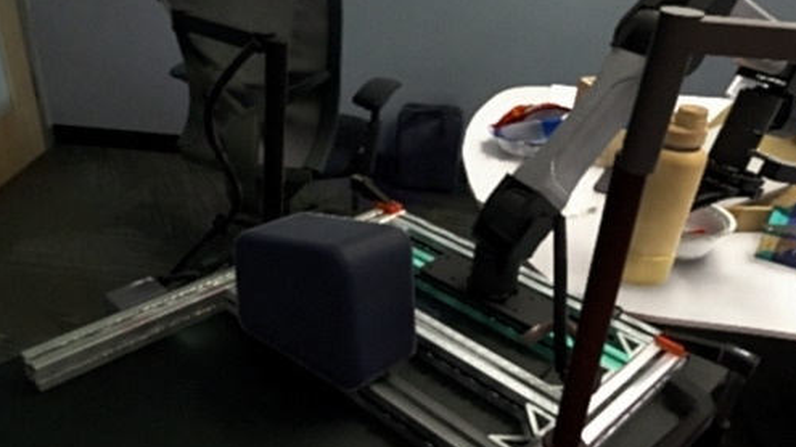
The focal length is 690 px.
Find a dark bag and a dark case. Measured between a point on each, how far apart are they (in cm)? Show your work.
Dark bag: pixel (422, 169), depth: about 301.4 cm
Dark case: pixel (298, 304), depth: about 73.8 cm
Gap in the image plane: about 66.4 cm
Depth gap = 301.4 - 73.8 = 227.6 cm
Total distance = sqrt(gap in the image plane^2 + depth gap^2) = sqrt(66.4^2 + 227.6^2) = 237.1 cm
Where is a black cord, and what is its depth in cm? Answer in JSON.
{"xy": [232, 177], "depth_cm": 92.4}
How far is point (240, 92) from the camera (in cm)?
205.1
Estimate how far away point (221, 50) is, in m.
1.970
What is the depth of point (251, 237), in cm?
77.1
